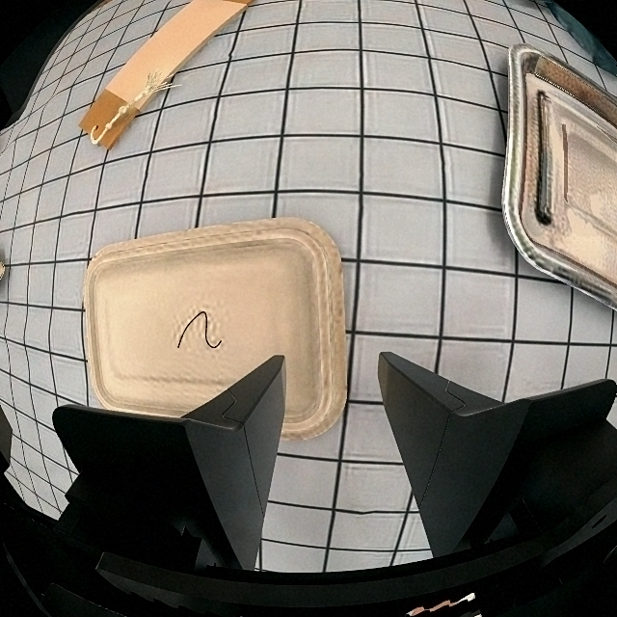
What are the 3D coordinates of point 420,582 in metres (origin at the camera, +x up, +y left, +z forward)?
(-0.031, -0.013, 0.023)

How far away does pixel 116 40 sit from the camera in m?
0.18

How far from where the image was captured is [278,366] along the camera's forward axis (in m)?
0.09

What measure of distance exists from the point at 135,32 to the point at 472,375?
41.6cm

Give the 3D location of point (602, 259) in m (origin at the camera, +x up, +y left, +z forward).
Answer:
(0.033, -0.198, 0.134)

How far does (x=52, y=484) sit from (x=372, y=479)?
0.32 metres

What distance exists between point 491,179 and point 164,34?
0.29 m

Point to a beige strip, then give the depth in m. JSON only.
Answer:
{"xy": [121, 98], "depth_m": 0.172}

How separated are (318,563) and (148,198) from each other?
28.1cm

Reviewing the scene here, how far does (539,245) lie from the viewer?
140mm

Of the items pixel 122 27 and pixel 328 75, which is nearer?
pixel 328 75

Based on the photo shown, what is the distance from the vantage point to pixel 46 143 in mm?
191

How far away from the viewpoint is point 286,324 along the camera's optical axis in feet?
0.50

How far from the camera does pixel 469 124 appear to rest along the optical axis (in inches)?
5.79

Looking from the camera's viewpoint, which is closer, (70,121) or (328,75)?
(328,75)

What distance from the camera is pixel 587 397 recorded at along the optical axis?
0.04 meters

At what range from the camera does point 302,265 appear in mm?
154
